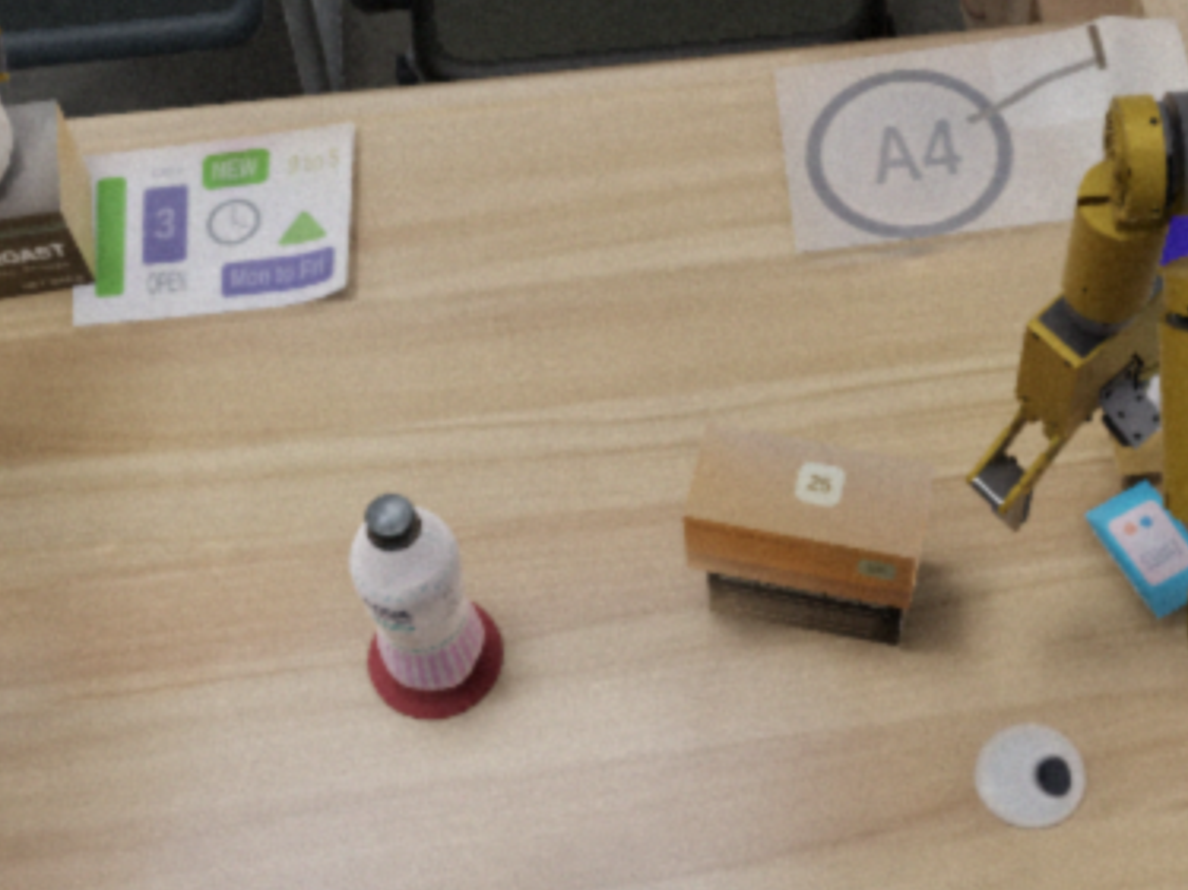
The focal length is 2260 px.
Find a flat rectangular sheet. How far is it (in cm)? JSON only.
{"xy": [932, 109], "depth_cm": 177.7}
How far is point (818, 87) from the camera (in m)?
1.786
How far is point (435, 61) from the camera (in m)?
2.220
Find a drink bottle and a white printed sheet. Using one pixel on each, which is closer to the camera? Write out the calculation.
Drink bottle: at (441, 616), depth ≈ 142.5 cm
White printed sheet: at (261, 235), depth ≈ 170.8 cm
Comparison: 142.5 < 170.8
Closer to the camera: drink bottle
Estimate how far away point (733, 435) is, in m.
1.461
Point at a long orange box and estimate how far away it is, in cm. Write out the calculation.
Position in the image: (742, 486)
Edge pixels: (687, 492), (921, 536)
Span in pixels = √((921 − 687)² + (536 − 492)²) = 238 px
Real span ≈ 15.2 cm
Distance from the camera = focal length × real span / span in pixels = 2260 × 15.2 / 238 = 144.3 cm
